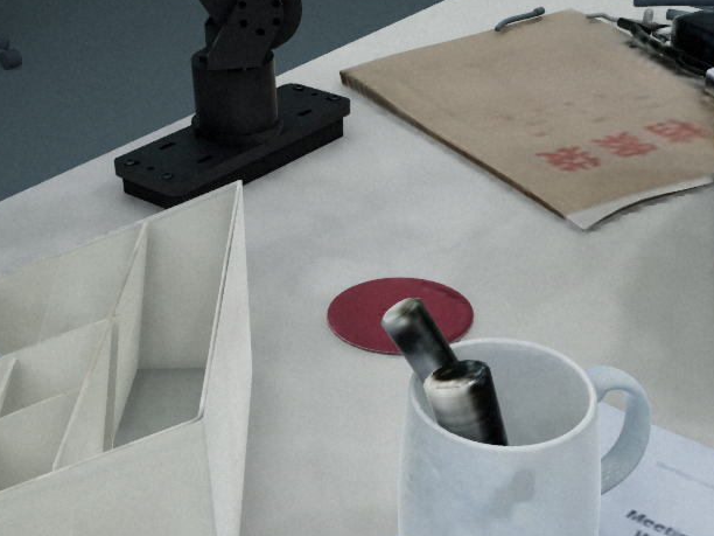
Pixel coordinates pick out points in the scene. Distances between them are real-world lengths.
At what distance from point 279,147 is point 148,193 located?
0.107 metres

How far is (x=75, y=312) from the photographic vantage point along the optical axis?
2.415 ft

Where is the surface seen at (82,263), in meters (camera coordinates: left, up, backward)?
(0.153, 0.003, -0.722)

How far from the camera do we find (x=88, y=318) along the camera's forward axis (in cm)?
73.8

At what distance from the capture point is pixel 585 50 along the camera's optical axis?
1.208 metres

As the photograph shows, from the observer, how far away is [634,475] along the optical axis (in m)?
0.659

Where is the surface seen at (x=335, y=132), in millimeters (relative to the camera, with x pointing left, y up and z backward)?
(17, 109, -1045)

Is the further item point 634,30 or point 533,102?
point 634,30

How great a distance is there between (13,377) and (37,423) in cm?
6.6

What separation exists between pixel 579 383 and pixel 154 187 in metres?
0.448

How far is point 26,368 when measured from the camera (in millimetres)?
633

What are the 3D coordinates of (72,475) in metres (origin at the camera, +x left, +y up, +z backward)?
(0.114, -0.083, -0.520)

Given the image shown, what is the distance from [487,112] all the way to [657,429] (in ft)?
1.447

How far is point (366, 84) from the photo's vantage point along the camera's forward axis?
1.116 m

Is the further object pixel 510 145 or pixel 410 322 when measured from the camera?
pixel 510 145

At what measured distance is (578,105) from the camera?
42.82 inches

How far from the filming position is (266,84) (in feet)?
3.155

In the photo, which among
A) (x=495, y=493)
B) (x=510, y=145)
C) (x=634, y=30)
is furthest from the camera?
(x=634, y=30)

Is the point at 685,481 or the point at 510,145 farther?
the point at 510,145

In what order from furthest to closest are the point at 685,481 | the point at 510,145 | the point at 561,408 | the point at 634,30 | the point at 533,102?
1. the point at 634,30
2. the point at 533,102
3. the point at 510,145
4. the point at 685,481
5. the point at 561,408

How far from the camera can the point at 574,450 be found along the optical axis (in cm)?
52.7

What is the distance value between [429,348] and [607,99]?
0.609m

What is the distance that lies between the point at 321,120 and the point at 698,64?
359 mm
